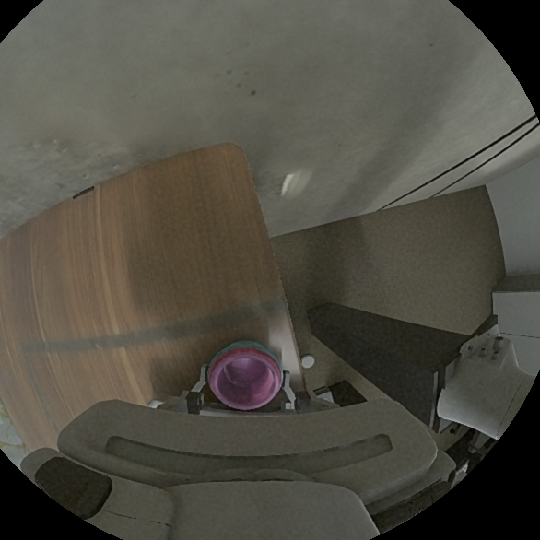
[request] Would the pink stacking cup @ <255, 349> remain out ahead of the end effector after it moves 50 mm forward?
[reply] No
[request] How far should the hand move laterally to line up with the pink stacking cup @ <255, 349>? Report lengths in mm. Number only. Use signs: + is right.
[reply] 7
[request] whats the distance to the purple stacking cup @ <235, 381> from the gripper fingers
Report lengths in mm. Number only.
[reply] 70
[request] how much distance between gripper fingers and the spot at <275, 415>
Report lengths in mm. Number only.
[reply] 53
[request] Tell me whether the jaws would still fall short of the spot at <258, 234> once pushed 50 mm along their axis.
[reply] Yes
[request] how do i move the hand so it points straight at the spot at <258, 234>, left/right and up/down
Report lengths in mm. Number only. Use signs: + is right and down.
[reply] (13, -155)
[request] how should u move the fingers to reach the spot at <232, 295> (side, height, depth)
Report lengths in mm. Number only. Count right and down and forward as positive.
[reply] (-17, -85, 81)
